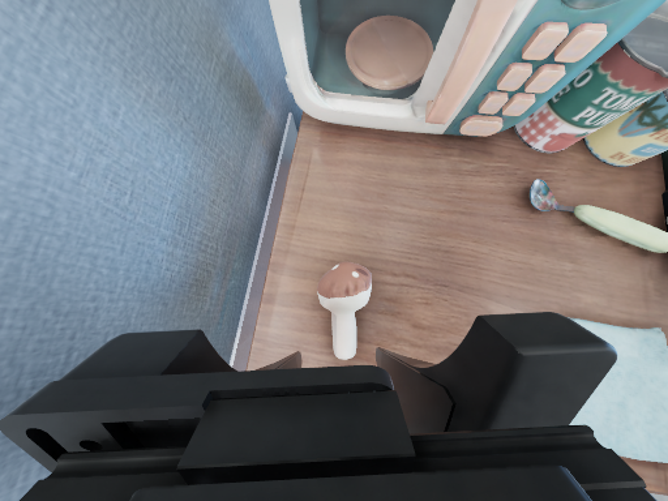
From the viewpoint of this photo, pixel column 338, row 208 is 208 mm away.
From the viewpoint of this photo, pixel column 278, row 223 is 206 mm away.
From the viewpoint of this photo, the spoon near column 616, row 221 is 186 mm away.
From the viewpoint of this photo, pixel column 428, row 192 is 209 mm away.
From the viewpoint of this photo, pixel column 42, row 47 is 107 mm away.
